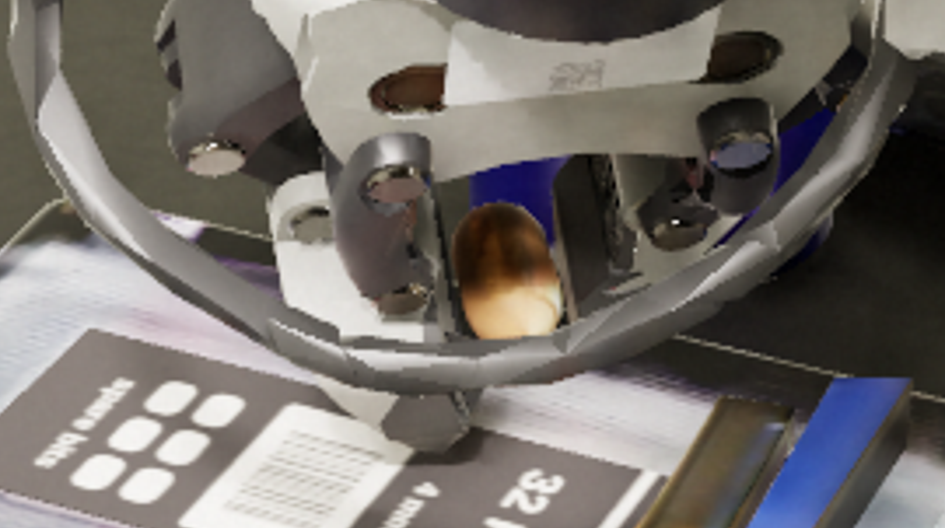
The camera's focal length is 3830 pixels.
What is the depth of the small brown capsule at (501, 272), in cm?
55.9
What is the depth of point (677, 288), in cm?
42.0
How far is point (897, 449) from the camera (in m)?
0.548
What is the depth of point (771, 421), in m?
0.547
